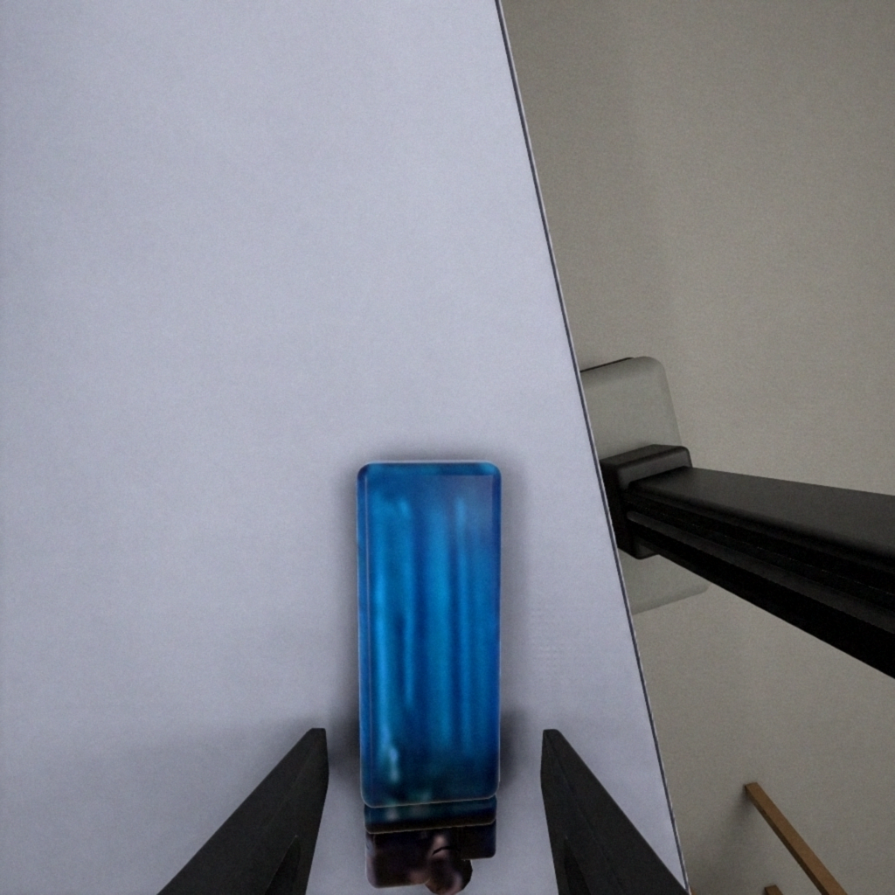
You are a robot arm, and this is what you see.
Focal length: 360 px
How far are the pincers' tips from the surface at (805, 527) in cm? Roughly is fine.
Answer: 38
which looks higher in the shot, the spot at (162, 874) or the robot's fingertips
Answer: the robot's fingertips
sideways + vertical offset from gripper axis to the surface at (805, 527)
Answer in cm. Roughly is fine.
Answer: 31 right, 5 down
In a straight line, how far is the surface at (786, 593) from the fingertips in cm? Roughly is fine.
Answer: 42
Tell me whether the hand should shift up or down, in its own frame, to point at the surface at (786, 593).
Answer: down
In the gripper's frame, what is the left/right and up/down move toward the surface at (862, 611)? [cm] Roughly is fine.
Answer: 31 right, 9 down
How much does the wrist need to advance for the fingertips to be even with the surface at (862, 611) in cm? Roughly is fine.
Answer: 17
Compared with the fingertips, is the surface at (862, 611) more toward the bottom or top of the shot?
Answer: top
